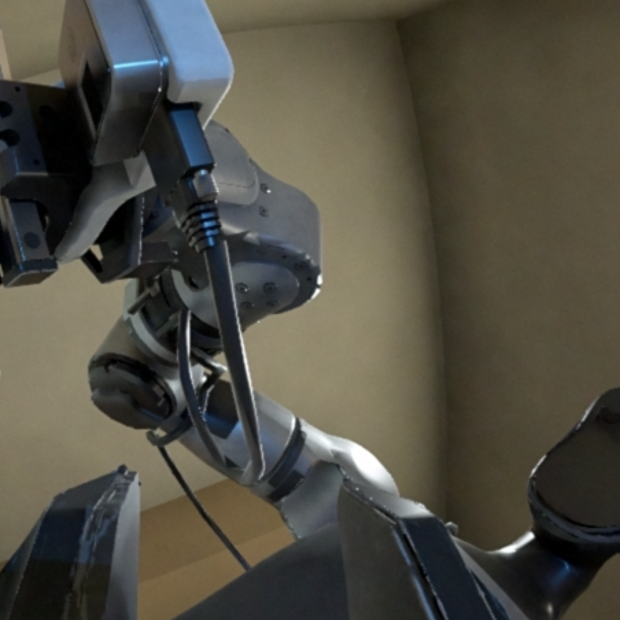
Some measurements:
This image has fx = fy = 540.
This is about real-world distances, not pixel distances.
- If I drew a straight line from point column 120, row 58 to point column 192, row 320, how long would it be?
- 18.5 centimeters.
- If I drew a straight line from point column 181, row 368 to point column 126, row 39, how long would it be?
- 15.4 centimeters.
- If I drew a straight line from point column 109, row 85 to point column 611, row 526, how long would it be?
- 32.0 centimeters.
